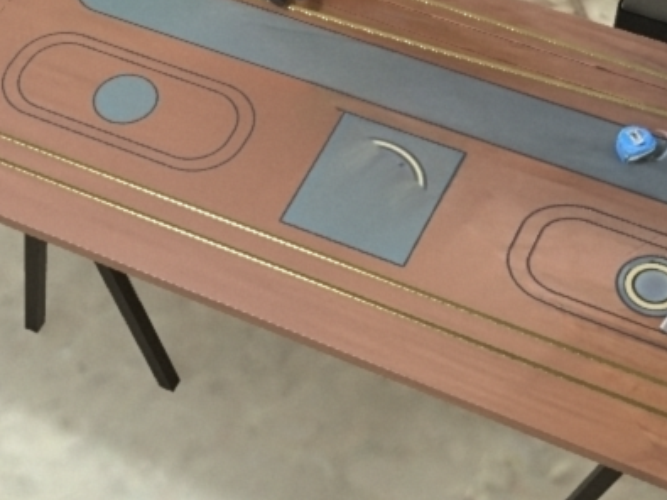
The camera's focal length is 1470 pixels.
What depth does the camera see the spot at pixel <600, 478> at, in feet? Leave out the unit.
9.3
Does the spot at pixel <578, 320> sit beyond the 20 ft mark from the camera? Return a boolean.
false
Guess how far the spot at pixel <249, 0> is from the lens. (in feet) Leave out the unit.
9.4
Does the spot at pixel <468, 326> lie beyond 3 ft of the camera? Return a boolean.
true
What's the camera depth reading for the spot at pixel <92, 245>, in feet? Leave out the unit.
8.3
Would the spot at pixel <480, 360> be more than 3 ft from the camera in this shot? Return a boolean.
true
